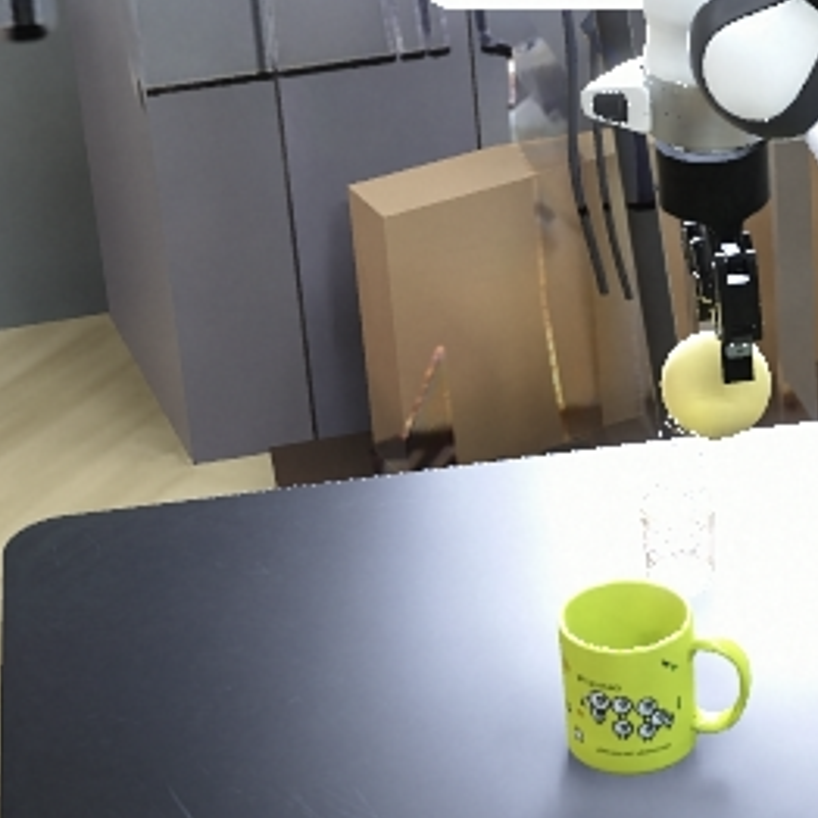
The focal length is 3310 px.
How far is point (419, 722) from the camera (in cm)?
218.9
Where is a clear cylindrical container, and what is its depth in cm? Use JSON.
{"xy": [691, 516], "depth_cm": 226.7}
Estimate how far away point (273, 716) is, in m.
2.210
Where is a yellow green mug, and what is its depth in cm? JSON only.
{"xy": [629, 654], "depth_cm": 207.2}
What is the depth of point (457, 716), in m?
2.192
